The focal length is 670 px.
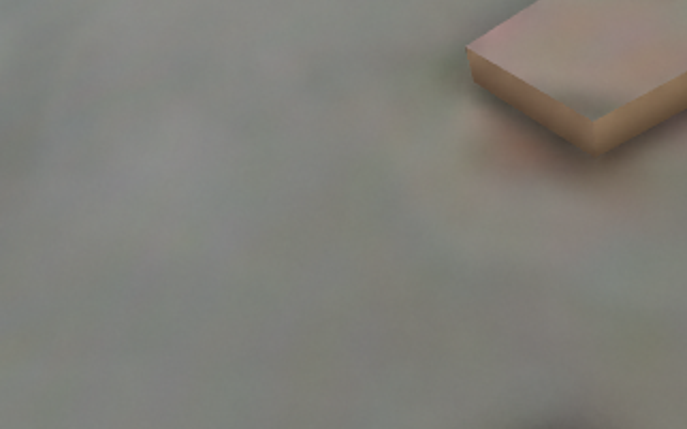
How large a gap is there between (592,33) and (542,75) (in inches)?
0.56

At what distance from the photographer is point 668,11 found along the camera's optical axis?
5.17 inches

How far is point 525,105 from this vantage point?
140mm

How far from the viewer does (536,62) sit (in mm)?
135

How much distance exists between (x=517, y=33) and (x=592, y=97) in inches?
0.97

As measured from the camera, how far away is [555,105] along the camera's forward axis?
0.426 feet

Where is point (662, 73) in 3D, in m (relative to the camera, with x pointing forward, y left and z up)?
(0.124, -0.060, 0.027)

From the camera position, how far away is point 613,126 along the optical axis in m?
0.126

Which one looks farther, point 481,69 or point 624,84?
point 481,69

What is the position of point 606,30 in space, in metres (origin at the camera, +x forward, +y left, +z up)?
(0.134, -0.054, 0.038)

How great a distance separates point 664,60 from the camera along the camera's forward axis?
0.411 ft

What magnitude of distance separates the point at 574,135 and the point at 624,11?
2.9 cm

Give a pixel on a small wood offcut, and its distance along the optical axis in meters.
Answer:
[606,65], 0.129 meters

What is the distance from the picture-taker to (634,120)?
0.127 m

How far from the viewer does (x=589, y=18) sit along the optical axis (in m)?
0.137
